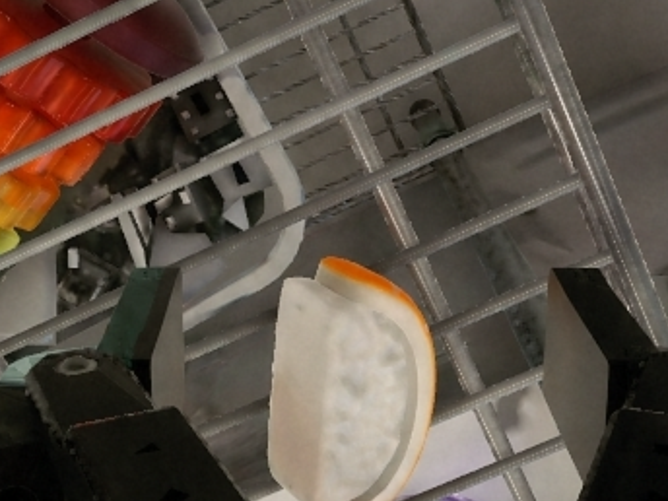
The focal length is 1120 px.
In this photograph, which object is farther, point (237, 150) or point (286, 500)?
point (286, 500)

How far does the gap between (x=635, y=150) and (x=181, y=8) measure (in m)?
0.35

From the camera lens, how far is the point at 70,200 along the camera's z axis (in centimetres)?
75.8

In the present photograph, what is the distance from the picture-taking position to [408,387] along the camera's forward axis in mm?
255

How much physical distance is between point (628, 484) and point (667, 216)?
0.61 meters

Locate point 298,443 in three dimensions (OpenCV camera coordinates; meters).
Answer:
(-0.008, 0.043, 0.253)

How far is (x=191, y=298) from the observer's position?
2.491ft

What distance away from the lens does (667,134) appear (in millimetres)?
818

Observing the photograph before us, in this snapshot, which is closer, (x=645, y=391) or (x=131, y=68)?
(x=645, y=391)

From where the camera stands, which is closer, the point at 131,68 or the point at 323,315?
the point at 323,315

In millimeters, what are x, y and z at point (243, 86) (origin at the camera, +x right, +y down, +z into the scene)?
(-57, -103, 705)

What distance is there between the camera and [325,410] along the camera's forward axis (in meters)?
0.24

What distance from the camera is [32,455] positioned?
0.12m

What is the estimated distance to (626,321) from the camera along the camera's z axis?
0.495 feet

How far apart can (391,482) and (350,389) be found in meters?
0.03

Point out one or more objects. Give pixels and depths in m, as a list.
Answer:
- toy sushi [338,422]: 0.244 m

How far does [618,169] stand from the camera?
2.600 feet

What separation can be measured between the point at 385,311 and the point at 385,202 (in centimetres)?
3.1
